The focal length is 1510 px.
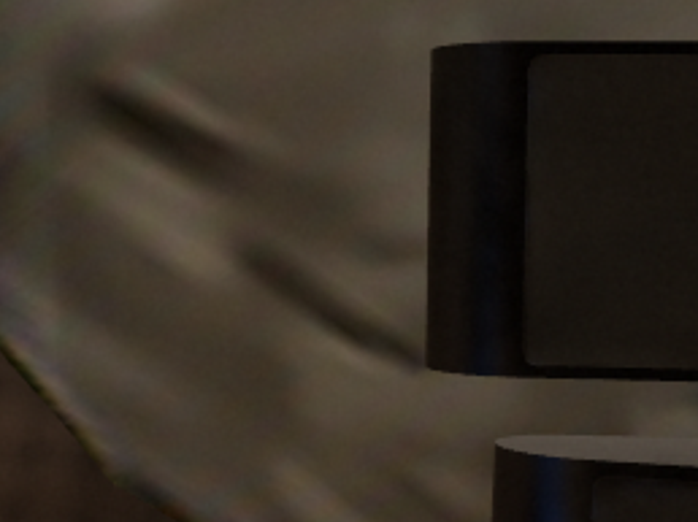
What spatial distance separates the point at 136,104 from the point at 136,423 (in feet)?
0.13

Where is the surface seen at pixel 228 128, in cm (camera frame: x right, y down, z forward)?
(-1.3, -1.5, 17.0)

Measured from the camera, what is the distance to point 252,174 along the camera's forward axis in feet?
0.57

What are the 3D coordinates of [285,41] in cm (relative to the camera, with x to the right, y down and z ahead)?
(-0.7, -2.4, 16.9)

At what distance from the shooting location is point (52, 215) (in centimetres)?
16.3

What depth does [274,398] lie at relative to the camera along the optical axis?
0.19 metres

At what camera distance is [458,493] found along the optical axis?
0.20 m

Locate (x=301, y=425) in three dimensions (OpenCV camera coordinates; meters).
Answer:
(-0.006, 0.021, 0.189)

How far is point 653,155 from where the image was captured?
0.13 meters

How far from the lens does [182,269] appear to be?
0.571ft

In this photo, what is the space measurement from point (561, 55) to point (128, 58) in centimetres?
5.3

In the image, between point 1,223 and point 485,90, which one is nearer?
point 485,90

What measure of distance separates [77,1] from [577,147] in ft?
0.19

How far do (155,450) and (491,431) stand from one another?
4.6 cm

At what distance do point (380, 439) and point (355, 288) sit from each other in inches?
0.85

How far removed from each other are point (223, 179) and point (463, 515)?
60 millimetres

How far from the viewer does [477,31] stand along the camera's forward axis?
0.18 m

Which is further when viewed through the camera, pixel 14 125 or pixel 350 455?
pixel 350 455

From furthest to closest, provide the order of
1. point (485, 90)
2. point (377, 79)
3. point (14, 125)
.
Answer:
point (377, 79)
point (14, 125)
point (485, 90)

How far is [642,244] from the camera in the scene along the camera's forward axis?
126mm

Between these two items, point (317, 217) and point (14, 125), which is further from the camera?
point (317, 217)

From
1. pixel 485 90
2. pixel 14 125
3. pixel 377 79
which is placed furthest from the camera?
pixel 377 79

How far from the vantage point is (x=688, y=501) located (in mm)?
124
